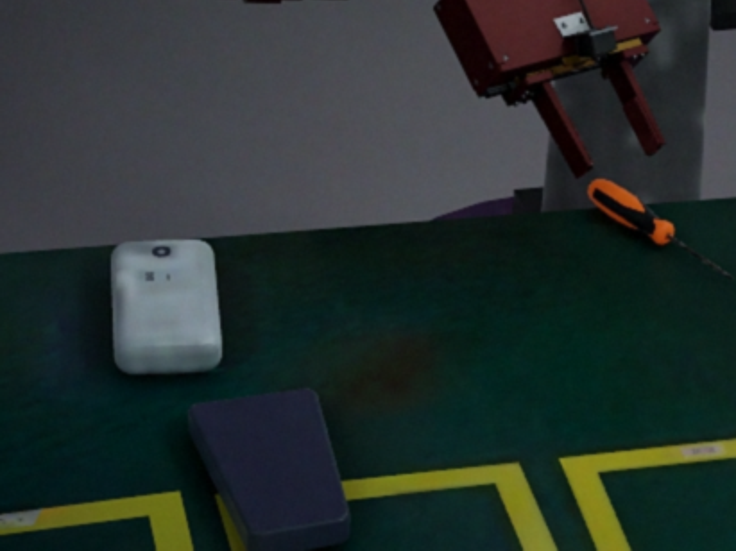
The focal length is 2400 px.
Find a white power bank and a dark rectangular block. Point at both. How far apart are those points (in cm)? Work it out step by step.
White power bank: at (165, 333), depth ≈ 163.3 cm
Dark rectangular block: at (255, 466), depth ≈ 150.9 cm
Offset across the image ≈ 10.6 cm
Depth offset = 163.3 - 150.9 = 12.4 cm
Straight-line distance = sqrt(offset across the image^2 + depth offset^2) = sqrt(10.6^2 + 12.4^2) = 16.3 cm
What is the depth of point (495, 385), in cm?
164.9
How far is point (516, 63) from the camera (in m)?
1.830
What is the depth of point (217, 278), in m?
1.761
